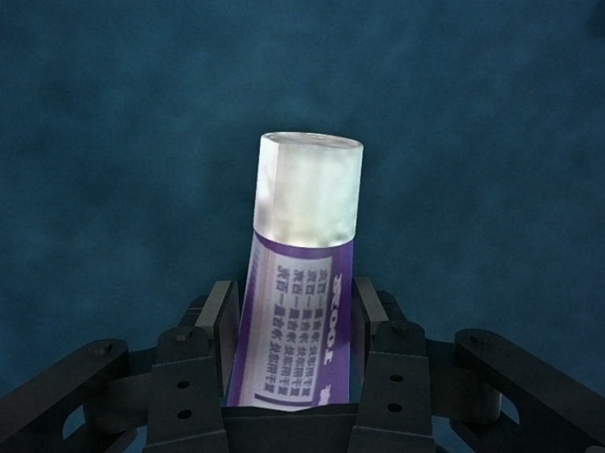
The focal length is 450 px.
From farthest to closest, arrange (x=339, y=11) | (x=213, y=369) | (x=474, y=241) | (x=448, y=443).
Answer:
(x=448, y=443), (x=474, y=241), (x=339, y=11), (x=213, y=369)

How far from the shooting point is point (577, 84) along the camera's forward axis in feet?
0.532

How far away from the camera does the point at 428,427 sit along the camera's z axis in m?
0.072

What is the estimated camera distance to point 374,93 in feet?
0.530

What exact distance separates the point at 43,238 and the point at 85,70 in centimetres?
6.5

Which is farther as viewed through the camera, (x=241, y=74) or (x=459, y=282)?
(x=459, y=282)

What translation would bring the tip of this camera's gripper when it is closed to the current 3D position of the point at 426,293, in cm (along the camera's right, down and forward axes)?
(5.3, -0.2, 2.6)

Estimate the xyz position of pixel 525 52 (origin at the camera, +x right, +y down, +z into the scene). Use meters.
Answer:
(0.078, -0.061, 0.159)

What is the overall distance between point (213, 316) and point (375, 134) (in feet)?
0.285

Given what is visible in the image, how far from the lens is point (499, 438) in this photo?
10.4 cm

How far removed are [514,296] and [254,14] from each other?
0.478 feet

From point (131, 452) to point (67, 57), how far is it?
0.532 ft

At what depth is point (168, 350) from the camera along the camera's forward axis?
0.107m

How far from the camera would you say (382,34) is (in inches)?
6.18

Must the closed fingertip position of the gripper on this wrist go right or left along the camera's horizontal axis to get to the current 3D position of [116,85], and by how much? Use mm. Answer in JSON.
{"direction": "left", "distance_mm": 62}

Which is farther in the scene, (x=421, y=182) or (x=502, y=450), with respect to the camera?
(x=421, y=182)

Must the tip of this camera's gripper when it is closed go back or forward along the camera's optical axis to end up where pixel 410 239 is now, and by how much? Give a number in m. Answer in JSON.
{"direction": "forward", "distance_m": 0.020}

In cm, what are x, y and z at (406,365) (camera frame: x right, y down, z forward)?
(2.1, 2.8, 9.0)

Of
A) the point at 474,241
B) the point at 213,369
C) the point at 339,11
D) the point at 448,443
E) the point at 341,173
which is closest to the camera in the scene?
the point at 213,369

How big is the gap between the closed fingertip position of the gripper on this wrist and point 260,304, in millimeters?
16

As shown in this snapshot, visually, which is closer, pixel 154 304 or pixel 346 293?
pixel 346 293

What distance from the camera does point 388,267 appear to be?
178 millimetres

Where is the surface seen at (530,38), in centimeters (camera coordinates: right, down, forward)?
(7.9, -6.6, 15.8)

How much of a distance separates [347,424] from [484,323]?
0.122m

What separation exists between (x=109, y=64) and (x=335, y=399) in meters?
0.141

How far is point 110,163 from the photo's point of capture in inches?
6.54

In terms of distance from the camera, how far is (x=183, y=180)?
0.168 meters
